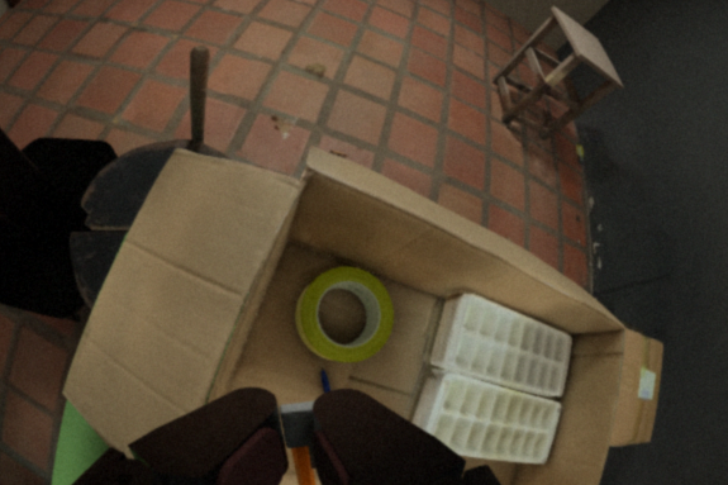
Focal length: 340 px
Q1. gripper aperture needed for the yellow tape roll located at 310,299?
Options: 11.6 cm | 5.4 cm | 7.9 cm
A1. 11.6 cm

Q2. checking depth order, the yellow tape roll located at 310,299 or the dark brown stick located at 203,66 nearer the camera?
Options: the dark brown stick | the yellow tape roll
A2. the dark brown stick

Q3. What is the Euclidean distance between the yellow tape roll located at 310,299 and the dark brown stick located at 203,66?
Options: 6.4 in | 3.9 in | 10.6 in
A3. 10.6 in

